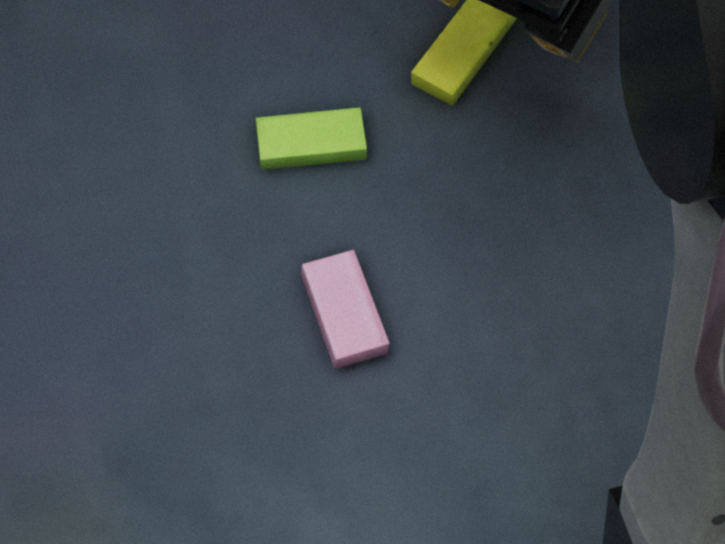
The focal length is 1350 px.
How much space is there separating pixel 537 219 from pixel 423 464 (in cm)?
16.6

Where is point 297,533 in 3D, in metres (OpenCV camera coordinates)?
(-0.033, 0.133, 0.687)

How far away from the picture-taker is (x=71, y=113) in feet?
2.657

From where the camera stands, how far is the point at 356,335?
0.727 metres

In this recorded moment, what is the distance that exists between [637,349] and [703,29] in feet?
1.397

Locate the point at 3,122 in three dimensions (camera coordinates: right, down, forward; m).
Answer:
(-0.213, -0.089, 0.806)

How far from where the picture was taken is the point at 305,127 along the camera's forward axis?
79.3 cm

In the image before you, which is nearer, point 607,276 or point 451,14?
point 607,276

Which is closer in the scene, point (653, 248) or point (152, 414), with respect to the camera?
point (152, 414)

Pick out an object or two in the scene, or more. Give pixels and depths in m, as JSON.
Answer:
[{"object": "yellow long block", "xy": [466, 56], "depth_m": 0.821}, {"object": "pink block", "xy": [343, 291], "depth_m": 0.740}, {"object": "light green block", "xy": [318, 144], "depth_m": 0.787}]

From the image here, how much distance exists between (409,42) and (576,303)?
20.4 centimetres

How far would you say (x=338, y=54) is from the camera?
32.87 inches

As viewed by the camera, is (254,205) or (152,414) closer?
(152,414)

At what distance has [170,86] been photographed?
0.821 meters

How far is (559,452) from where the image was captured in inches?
27.95

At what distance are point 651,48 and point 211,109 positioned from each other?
48.0 centimetres

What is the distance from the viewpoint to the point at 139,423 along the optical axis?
0.715 metres

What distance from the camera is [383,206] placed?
2.566ft
